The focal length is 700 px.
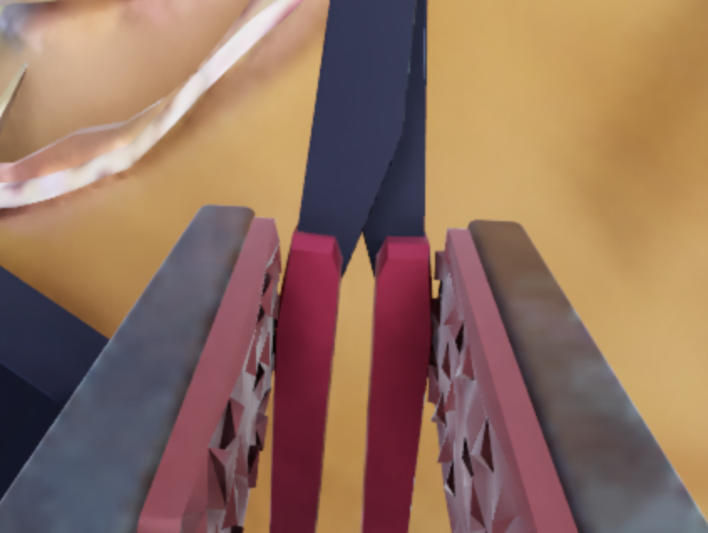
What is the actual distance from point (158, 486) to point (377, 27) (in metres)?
0.044

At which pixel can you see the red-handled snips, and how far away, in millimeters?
(390, 24), 62 millimeters

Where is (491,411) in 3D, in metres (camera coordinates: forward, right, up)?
(0.043, 0.008, -0.009)

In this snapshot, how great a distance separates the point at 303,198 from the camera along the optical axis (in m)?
0.067

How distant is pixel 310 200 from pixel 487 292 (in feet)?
0.067

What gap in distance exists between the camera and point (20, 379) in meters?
0.111

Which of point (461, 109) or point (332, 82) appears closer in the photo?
point (332, 82)

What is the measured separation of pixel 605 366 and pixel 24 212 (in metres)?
0.130

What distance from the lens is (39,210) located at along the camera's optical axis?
14.4 centimetres

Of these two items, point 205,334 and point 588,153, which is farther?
point 588,153

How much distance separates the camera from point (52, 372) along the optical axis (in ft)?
0.384

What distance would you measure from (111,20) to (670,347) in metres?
0.143

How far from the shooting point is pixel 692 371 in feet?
0.454

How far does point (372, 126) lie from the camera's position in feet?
0.213

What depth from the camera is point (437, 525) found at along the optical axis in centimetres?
14.7

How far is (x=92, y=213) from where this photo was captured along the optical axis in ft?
0.473

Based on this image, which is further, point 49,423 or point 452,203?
point 452,203

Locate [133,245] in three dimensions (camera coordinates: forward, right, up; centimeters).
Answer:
(14.5, -4.6, 0.4)
